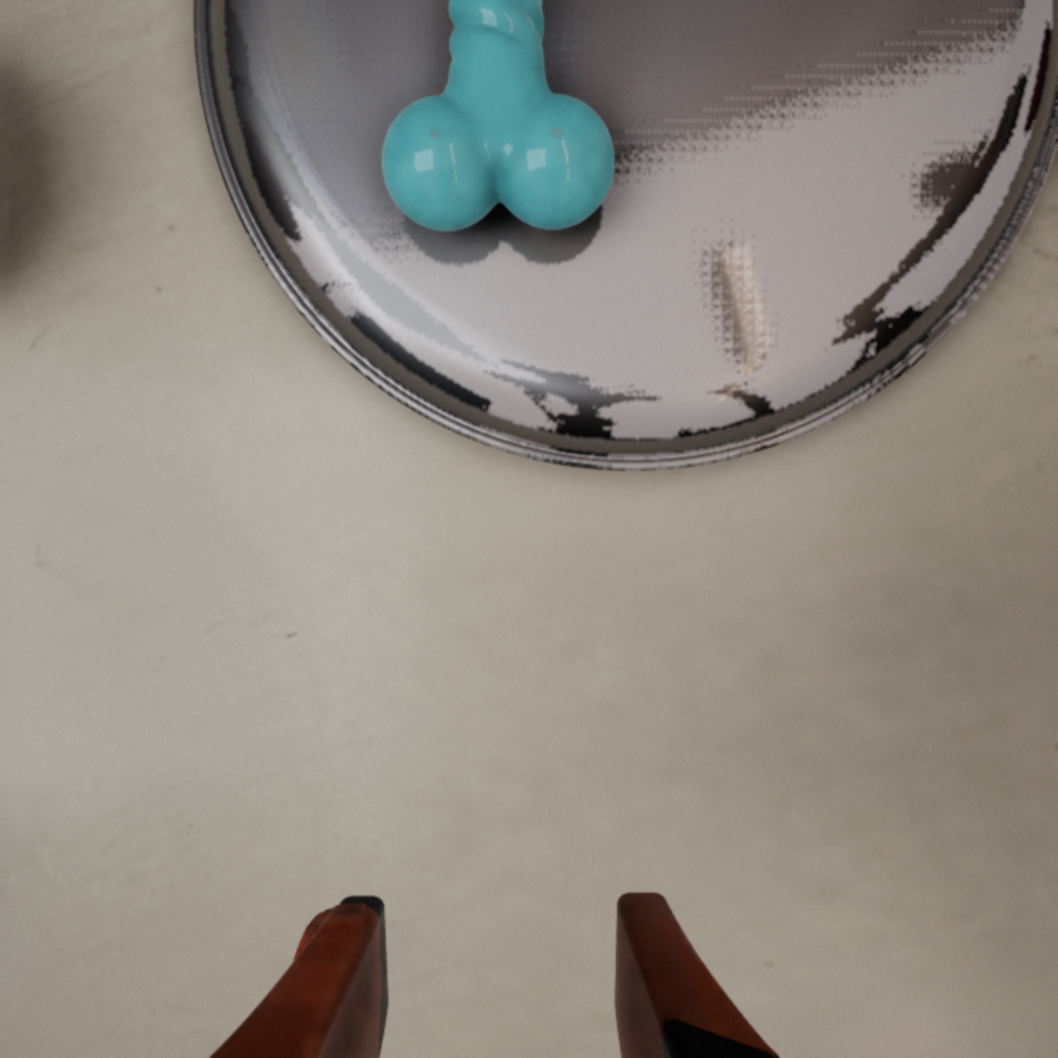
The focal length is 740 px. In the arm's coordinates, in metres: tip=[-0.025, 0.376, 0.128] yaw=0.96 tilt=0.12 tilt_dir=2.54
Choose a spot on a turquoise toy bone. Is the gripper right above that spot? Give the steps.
Turquoise toy bone: at (536, 168)
Where the gripper would land: (516, 721)
Offset right in the picture ~ 0.005 m
Offset up in the picture ~ 0.150 m
Picture right, in the arm's axes = (cos(yaw), sin(yaw)) = (cos(0.96), sin(0.96)) = (0.574, 0.819)
Picture up, in the arm's axes = (-sin(yaw), cos(yaw)) = (-0.819, 0.574)
Move = offset right * picture right + offset up * picture up = 0.005 * (0.574, 0.819) + 0.150 * (-0.819, 0.574) = (-0.120, 0.090) m
Goal = tip + move = (-0.025, 0.376) + (-0.120, 0.090) = (-0.145, 0.466) m
Length of the move = sqrt((-0.120)**2 + 0.090**2) = 0.150 m
Lined up (within 0.02 m)? 0.150 >= 0.02, so no
